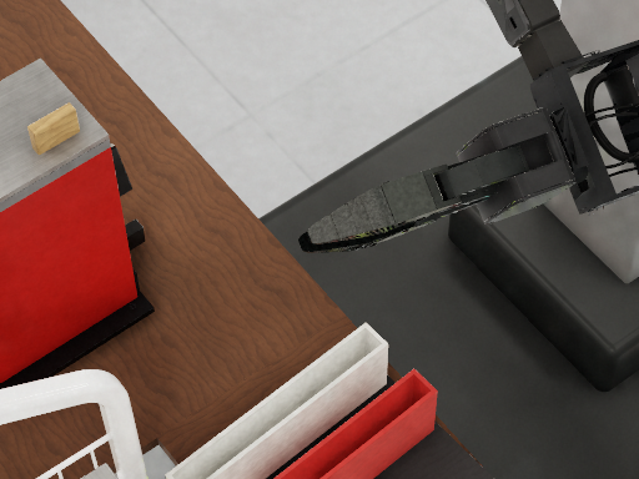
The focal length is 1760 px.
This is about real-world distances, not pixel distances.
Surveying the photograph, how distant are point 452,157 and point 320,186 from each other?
156 millimetres

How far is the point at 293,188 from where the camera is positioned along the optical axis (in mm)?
2376

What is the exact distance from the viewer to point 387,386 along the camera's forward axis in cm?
117.0

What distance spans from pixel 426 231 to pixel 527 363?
19.7 centimetres

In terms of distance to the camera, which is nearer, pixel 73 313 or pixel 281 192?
pixel 73 313

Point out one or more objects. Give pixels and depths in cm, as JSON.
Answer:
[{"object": "snack rack", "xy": [122, 442], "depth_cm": 106.9}]

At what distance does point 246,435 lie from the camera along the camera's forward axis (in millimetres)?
1107

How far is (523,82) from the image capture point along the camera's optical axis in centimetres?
206.3

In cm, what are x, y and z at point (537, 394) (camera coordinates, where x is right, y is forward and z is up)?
(22.7, 182.7, -16.2)

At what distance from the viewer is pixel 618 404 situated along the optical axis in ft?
5.970

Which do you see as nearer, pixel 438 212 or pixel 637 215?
pixel 438 212

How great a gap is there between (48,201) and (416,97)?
1442mm

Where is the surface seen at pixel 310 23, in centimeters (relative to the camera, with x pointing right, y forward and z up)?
(-1.4, 254.2, 31.4)

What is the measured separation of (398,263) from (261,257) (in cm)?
70.0

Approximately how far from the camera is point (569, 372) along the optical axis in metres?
1.842

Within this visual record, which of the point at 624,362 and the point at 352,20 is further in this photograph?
the point at 352,20

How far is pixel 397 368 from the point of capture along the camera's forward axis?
184.7 centimetres

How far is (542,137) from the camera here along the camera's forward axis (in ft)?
3.765
